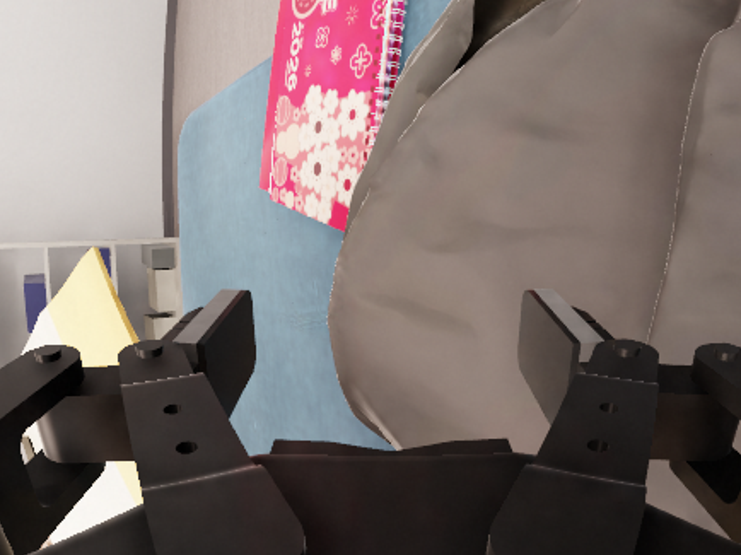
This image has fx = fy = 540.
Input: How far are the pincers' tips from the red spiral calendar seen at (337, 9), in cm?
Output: 29.0 cm
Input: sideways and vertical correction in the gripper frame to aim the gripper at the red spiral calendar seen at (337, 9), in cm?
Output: left 3.3 cm, up 13.2 cm
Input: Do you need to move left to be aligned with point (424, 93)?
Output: no
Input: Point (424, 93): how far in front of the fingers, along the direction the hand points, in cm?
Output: 15.1 cm
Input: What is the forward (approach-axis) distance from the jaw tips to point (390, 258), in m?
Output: 0.101 m
